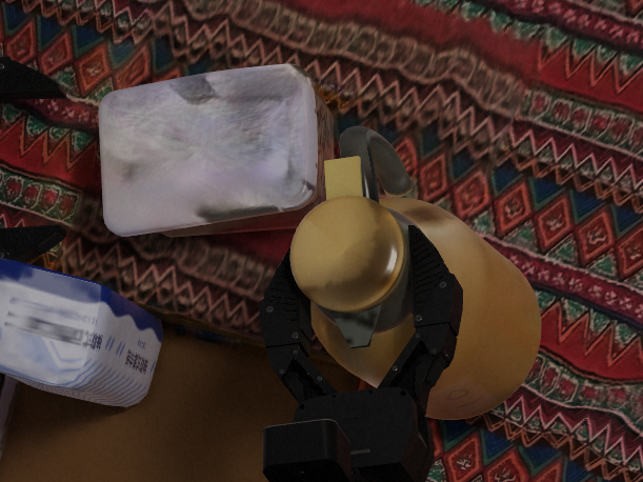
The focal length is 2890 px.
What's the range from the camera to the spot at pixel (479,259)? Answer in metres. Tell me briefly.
Roughly 2.01m from the viewpoint.

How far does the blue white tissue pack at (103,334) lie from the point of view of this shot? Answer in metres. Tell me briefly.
Around 2.13m.

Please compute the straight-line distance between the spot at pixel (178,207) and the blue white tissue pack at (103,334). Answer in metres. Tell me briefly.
I'd say 0.14m.

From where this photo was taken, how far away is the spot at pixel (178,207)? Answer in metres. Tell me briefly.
Approximately 2.21m.

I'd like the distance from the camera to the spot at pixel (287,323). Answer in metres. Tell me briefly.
1.93m.

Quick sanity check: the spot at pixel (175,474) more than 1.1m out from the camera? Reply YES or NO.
YES

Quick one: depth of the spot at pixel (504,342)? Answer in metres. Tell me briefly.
Approximately 2.08m.

